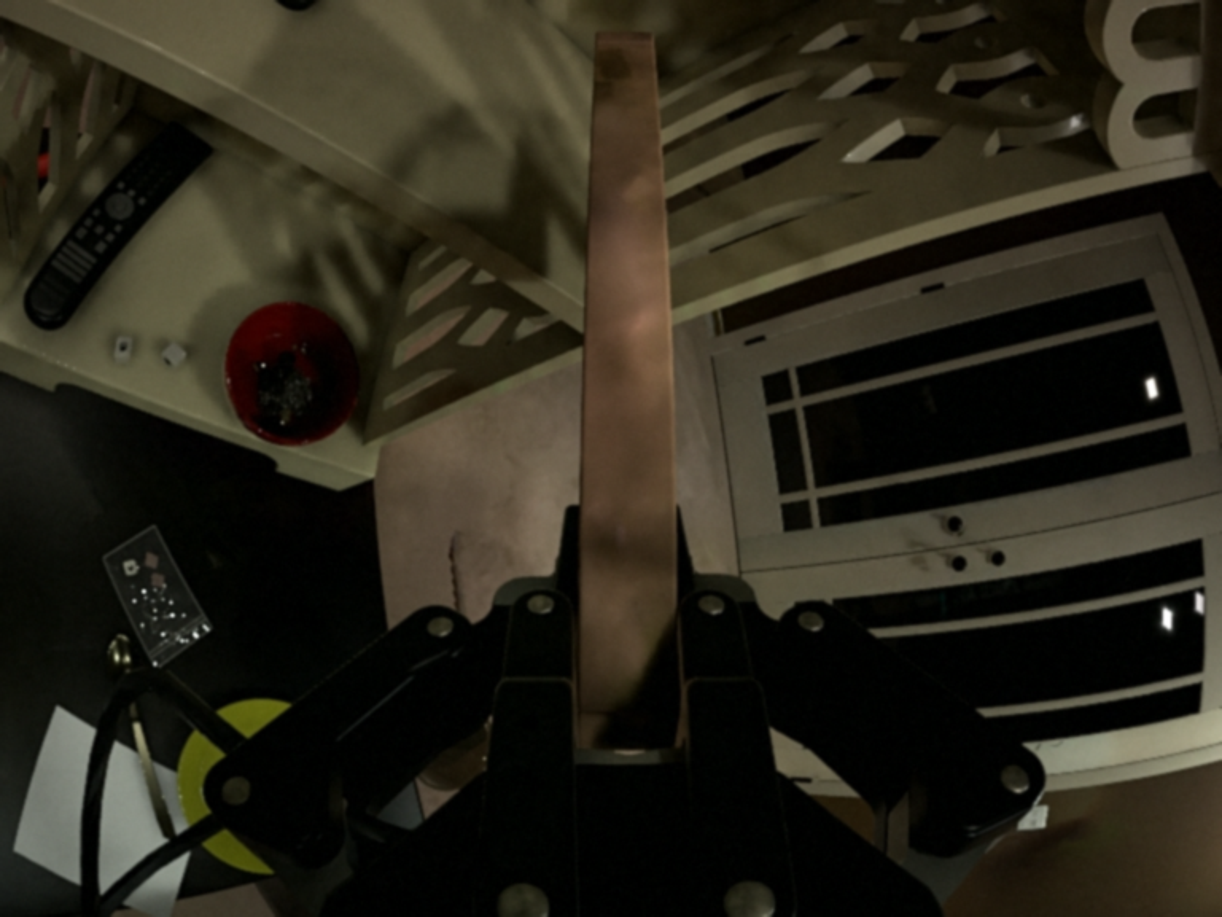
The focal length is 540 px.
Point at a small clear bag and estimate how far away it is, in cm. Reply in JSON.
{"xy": [172, 615], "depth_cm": 35.9}
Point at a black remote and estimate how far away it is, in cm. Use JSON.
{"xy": [161, 163], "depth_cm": 31.0}
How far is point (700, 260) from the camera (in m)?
0.264
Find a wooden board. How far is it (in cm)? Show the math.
Location: (640, 384)
Edge pixels: (582, 391), (673, 391)
Size in the image = 673 − 582 = 91 px
Actual size ≈ 1.9 cm
Distance from the camera = focal length × actual size ÷ size in the image = 540 × 1.9 ÷ 91 = 11.3 cm
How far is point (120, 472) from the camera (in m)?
0.351
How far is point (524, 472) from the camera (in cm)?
137.5
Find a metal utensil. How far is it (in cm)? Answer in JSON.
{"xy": [164, 827], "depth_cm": 29.1}
